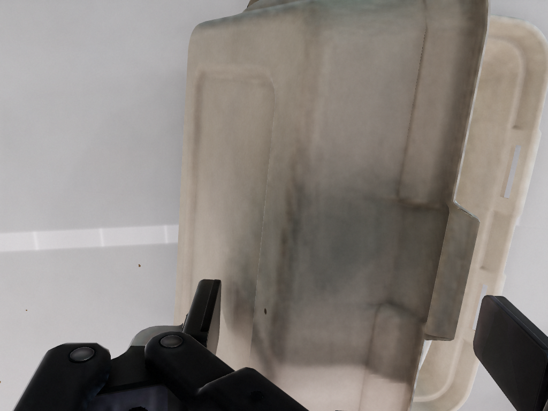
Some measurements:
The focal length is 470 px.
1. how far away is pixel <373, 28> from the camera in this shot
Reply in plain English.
The picture puts pixel <373, 28> at a depth of 9.9 cm.
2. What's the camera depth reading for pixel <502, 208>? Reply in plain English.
Pixel <502, 208> appears at a camera distance of 26.9 cm.
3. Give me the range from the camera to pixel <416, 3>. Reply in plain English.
Pixel <416, 3> appears at a camera distance of 10.0 cm.
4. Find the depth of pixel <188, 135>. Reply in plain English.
The picture puts pixel <188, 135> at a depth of 18.9 cm.
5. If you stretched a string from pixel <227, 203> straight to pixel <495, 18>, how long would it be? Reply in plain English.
The Euclidean distance from pixel <227, 203> to pixel <495, 18> measures 17.3 cm.
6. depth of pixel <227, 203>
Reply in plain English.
From the lens, pixel <227, 203> is about 15.6 cm away.
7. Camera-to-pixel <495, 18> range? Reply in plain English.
The distance between the lens and pixel <495, 18> is 23.3 cm.
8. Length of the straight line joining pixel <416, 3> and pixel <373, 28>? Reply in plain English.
The estimated distance from pixel <373, 28> to pixel <416, 3> is 1.1 cm.
